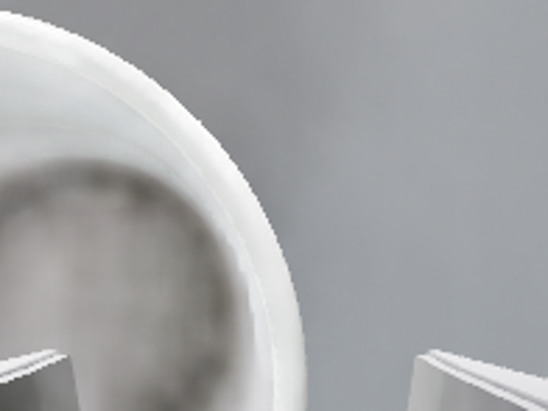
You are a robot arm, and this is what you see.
Operator: Is the gap between the camera and pixel (496, 289) smaller than 10 cm?
Robot: no
Operator: Is the gap between the camera and pixel (241, 146) smaller than 18 cm?
Robot: no
Operator: Is the gap between the camera and pixel (471, 320) smaller than 52 cm?
Robot: yes
